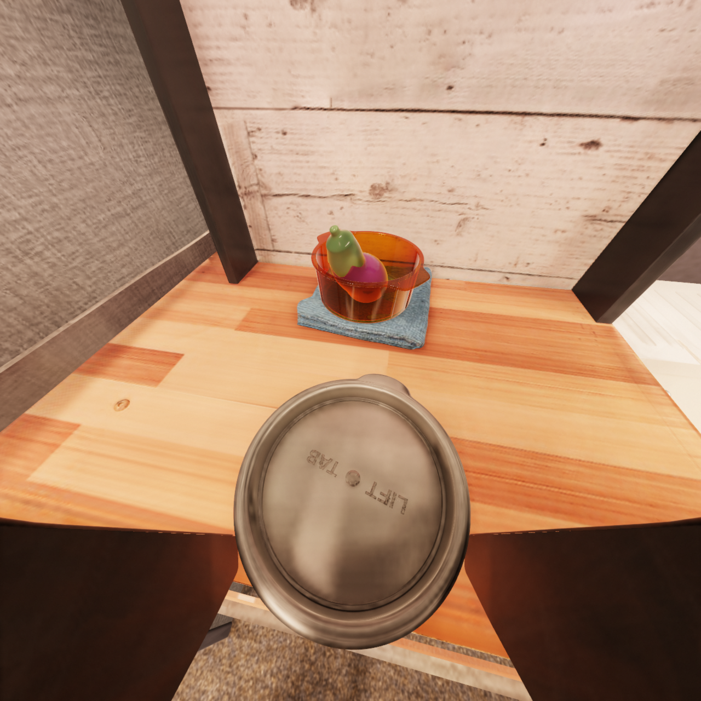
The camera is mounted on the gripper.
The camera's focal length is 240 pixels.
> If I'm looking through this camera, how far away is the blue cloth @ 404,328? Say it as you would aloud.
Eighteen centimetres
> If I'm looking through this camera, how far away is the purple toy eggplant @ 362,268? Say it as you would aloud.
Sixteen centimetres
> If I'm looking through this camera, how far away is the spot at 329,89? Say it as you would aloud.
Sixteen centimetres
> If I'm looking through this camera, how far away is the spot at 252,124? Say it as you would aloud.
Eighteen centimetres
> If I'm looking through this camera, how far away is the spot at 522,506? Say it as you would aloud.
Eleven centimetres
> If I'm looking through this camera, how far away is the spot at 397,153? Say it as you would aloud.
Eighteen centimetres
> Say the depth of the spot at 564,277. Say it as you would aloud.
Twenty-two centimetres
